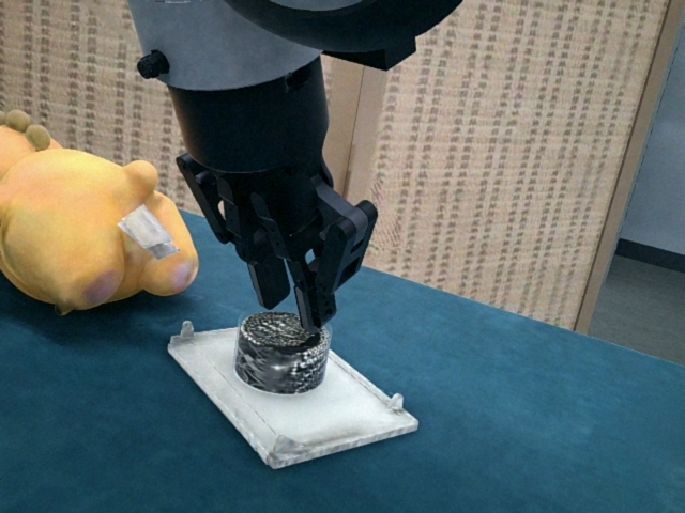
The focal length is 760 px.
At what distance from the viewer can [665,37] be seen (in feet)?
3.409

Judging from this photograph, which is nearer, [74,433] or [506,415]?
[74,433]

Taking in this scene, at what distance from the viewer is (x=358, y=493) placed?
0.388 meters

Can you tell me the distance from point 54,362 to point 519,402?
0.297 m

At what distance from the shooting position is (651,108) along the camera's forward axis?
1.080 m

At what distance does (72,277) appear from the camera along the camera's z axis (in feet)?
1.515

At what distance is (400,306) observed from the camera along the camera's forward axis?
623mm

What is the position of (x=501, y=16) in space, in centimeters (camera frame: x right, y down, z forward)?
(18.6, -28.2, 89.0)

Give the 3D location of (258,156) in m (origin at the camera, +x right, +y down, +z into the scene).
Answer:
(-0.039, -0.047, 0.356)

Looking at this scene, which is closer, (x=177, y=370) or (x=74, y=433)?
(x=74, y=433)

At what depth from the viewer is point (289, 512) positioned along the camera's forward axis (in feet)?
1.200

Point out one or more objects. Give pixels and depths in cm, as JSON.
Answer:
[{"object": "white flat rectangular slab", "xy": [268, 428], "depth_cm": 41.9}, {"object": "yellow plush toy", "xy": [70, 198], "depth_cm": 46.4}, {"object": "cylindrical container", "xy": [261, 360], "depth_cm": 44.4}]

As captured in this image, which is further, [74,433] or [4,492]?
[74,433]

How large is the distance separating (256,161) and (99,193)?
6.50 inches

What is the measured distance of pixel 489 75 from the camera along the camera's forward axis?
2.999ft

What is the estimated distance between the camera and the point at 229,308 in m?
0.567

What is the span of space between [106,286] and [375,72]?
45.3 cm

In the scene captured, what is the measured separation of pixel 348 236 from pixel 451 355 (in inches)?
8.53
